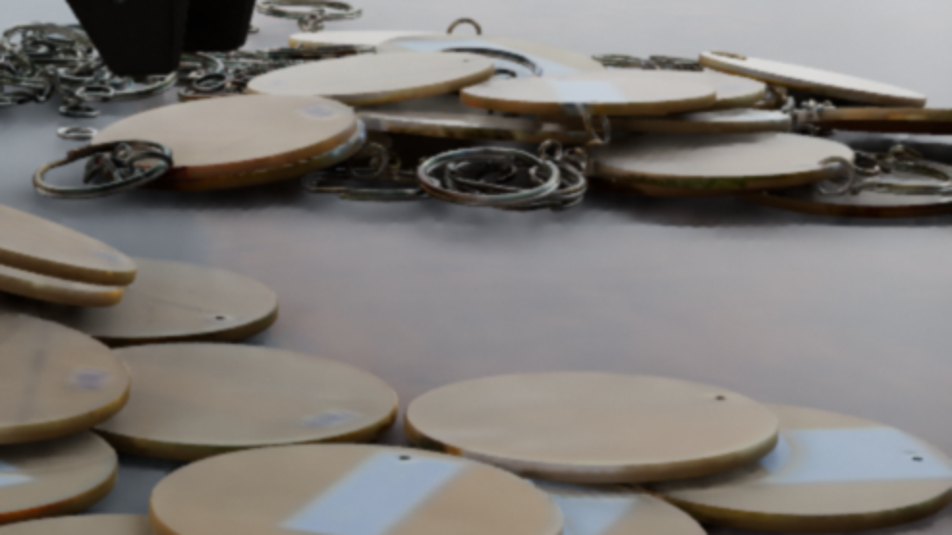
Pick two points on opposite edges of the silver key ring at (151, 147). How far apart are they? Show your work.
Physical size ≈ 2.6 cm
Opposite edges: (32, 186), (171, 152)
Size in pixels = √((171 − 32)² + (186 − 152)²) = 143 px
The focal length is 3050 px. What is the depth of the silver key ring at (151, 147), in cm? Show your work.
Depth = focal length × physical size / size in pixels = 3050 × 2.6 / 143 = 55.5 cm
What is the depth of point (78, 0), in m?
0.567
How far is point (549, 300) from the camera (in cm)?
50.0
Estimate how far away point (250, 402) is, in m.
0.424
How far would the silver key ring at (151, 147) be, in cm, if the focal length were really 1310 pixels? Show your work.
Depth = focal length × physical size / size in pixels = 1310 × 2.6 / 143 = 23.8 cm
